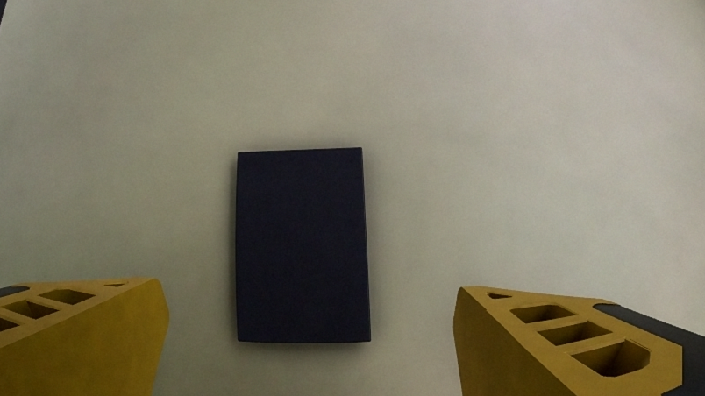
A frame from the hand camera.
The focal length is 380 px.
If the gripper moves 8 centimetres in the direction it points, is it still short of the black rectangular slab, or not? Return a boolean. false
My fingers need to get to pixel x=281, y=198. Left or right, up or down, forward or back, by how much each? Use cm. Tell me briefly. Head 1.4 centimetres left, 0.5 centimetres up and 5.3 centimetres forward.
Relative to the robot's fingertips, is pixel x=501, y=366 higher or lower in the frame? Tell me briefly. Pixel x=501, y=366 is lower in the frame.
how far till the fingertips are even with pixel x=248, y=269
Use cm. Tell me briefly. 3.8 centimetres ahead.
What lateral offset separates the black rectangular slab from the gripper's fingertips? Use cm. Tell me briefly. It comes to 1.1 centimetres left.
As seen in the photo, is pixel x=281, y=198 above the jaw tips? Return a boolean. True.
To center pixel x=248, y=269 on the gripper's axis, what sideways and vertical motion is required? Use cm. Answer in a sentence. It's 2.5 centimetres left and 1.7 centimetres down in the gripper's frame.
